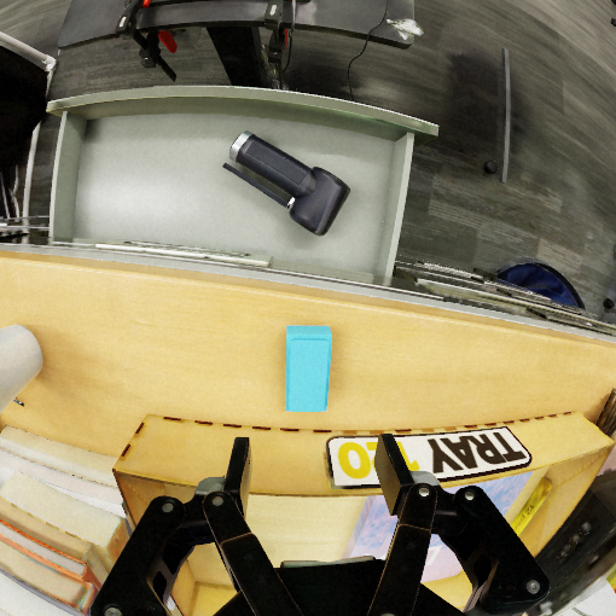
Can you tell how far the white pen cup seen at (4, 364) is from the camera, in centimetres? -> roughly 17.1 cm
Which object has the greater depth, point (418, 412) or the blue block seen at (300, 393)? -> point (418, 412)
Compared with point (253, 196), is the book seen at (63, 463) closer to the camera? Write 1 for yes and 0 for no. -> 1
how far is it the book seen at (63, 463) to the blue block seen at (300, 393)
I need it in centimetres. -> roughly 27.6 cm
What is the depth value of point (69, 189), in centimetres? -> roughly 38.5 cm
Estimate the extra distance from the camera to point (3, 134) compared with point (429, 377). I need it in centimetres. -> roughly 51.1 cm
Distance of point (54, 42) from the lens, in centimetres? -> roughly 78.5 cm
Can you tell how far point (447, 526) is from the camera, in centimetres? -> roughly 9.8 cm
